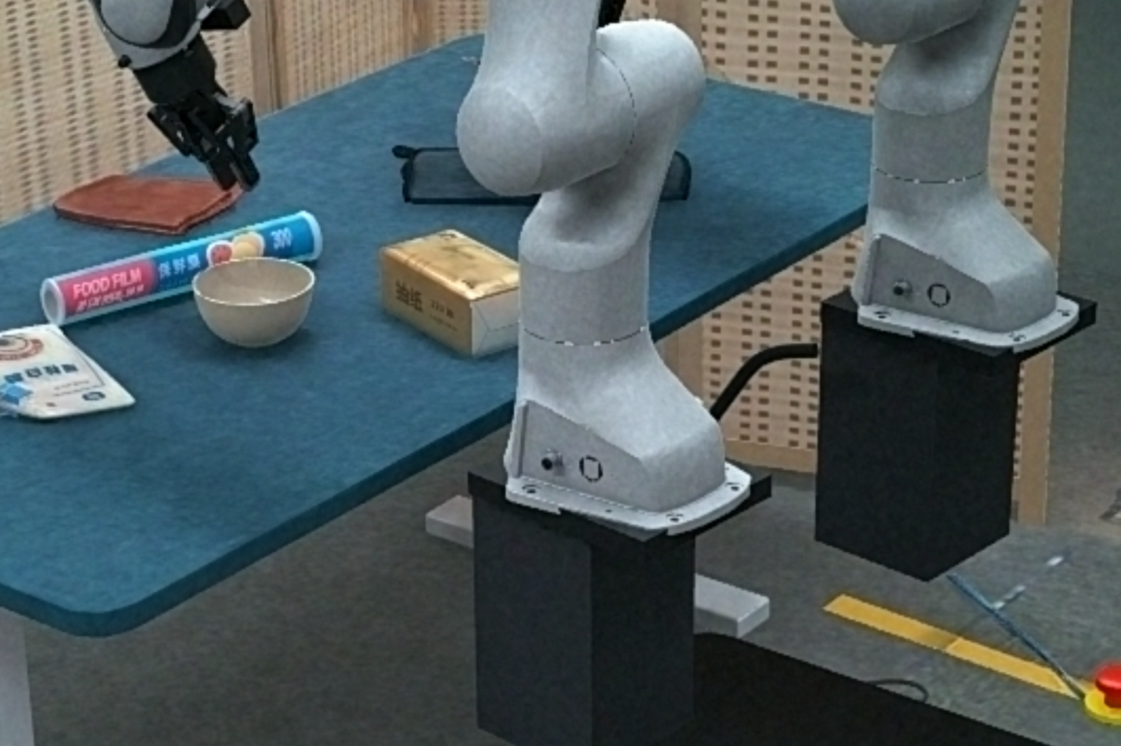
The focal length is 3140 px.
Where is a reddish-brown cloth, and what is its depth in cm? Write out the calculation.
Position in the image: (144, 207)
Edges: (54, 201), (227, 209)
Apparent size = sqrt((227 - 54)**2 + (209 - 201)**2) = 173 px
Real size ~ 18.8 cm
Depth = focal length * real size / apparent size = 3140 * 18.8 / 173 = 341.2 cm
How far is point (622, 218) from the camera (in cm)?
263.4
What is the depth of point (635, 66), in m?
2.591
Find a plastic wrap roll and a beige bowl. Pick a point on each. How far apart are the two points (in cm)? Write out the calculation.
Plastic wrap roll: pixel (91, 293), depth ~ 311.2 cm
Beige bowl: pixel (241, 304), depth ~ 300.2 cm
Difference in the image plane ~ 15.3 cm
Depth difference = 311.2 - 300.2 = 11.0 cm
Total distance = sqrt(difference in the image plane**2 + depth difference**2) = sqrt(15.3**2 + 11.0**2) = 18.8 cm
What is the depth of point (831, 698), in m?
3.341
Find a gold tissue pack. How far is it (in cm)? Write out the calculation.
Position in the image: (433, 287)
Edges: (429, 334), (476, 242)
Apparent size = sqrt((476 - 429)**2 + (334 - 242)**2) = 103 px
Real size ~ 10.7 cm
Depth = focal length * real size / apparent size = 3140 * 10.7 / 103 = 326.2 cm
